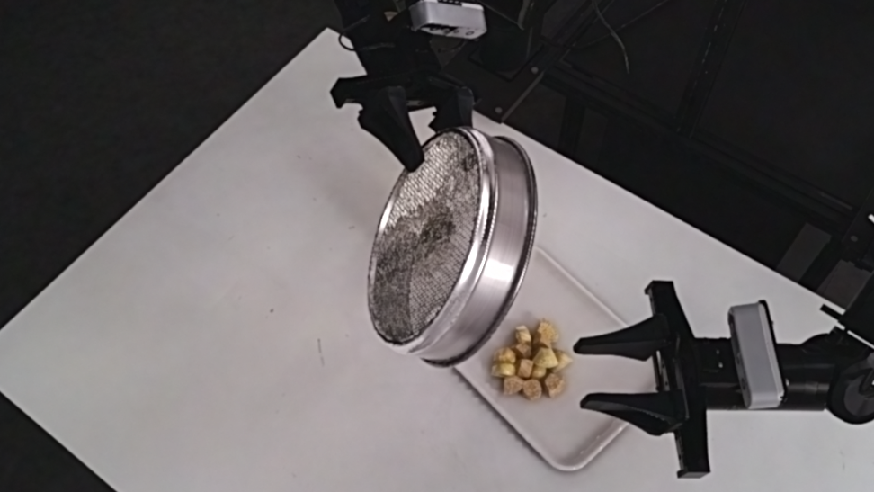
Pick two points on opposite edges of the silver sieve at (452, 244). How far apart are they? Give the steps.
Actual span ≈ 18.7 cm
Edge pixels: (416, 355), (489, 134)
Span in pixels = √((489 - 416)² + (355 - 134)²) = 233 px
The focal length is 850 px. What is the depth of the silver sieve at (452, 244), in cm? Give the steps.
Distance from the camera = focal length × actual span / span in pixels = 850 × 18.7 / 233 = 68.2 cm
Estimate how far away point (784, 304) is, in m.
1.067
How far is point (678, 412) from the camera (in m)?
0.655
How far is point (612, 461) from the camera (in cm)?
97.0
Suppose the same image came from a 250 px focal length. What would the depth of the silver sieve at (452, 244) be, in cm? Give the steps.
Distance from the camera = focal length × actual span / span in pixels = 250 × 18.7 / 233 = 20.1 cm
